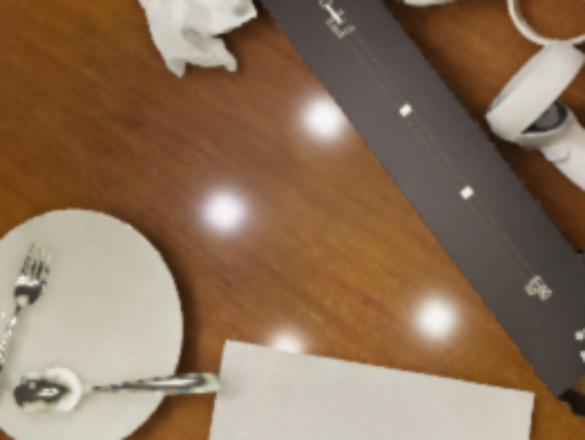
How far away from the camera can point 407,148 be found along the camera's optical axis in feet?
2.56

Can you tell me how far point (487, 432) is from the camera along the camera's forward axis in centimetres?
82.5

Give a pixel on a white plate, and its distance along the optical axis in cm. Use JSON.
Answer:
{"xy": [106, 313], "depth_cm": 91.9}

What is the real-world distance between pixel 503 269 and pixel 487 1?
249mm

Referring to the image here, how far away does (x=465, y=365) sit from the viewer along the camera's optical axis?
833 millimetres

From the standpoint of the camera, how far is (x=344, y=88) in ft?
2.62

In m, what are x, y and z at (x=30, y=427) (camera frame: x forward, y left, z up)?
(0.921, 0.239, -0.188)

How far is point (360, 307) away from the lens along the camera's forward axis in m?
0.86

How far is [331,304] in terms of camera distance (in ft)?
2.84

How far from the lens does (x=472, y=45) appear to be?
32.97 inches

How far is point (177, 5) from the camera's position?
0.87 meters

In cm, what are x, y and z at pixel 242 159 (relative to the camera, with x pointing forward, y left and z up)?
(89.3, 4.6, 5.7)

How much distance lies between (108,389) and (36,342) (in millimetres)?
96
